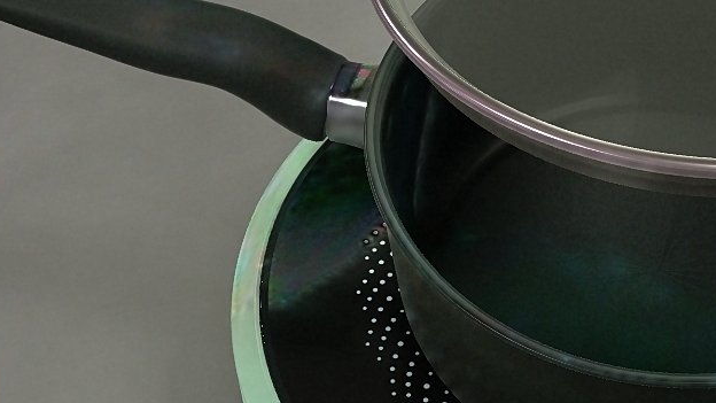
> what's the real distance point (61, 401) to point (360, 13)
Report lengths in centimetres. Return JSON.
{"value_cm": 23.9}
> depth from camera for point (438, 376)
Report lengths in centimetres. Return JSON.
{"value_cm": 57.7}
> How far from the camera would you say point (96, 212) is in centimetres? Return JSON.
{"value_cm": 74.4}
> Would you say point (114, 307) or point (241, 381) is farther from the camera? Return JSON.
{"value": "point (114, 307)"}
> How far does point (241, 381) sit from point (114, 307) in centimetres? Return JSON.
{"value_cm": 12.5}
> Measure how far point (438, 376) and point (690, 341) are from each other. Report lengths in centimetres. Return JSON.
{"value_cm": 8.8}
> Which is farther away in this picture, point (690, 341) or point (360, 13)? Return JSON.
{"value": "point (360, 13)"}
